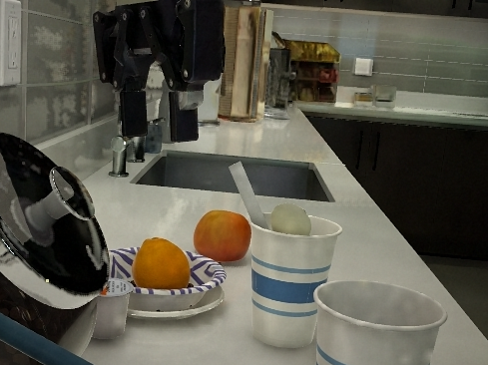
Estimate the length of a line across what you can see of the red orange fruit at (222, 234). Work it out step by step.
Actual size ≈ 6.7 cm
Edge pixels: (222, 210), (222, 262)
Apparent size = 262 - 210 = 52 px
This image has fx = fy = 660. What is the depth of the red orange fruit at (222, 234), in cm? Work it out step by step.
Distance from the camera = focal length · actual size / apparent size = 660 · 6.7 / 52 = 85.0 cm
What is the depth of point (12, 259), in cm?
37.6
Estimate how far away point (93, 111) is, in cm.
141.4
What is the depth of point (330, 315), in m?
0.420
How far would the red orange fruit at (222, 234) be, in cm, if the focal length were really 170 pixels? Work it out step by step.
Distance from the camera = focal length · actual size / apparent size = 170 · 6.7 / 52 = 21.9 cm
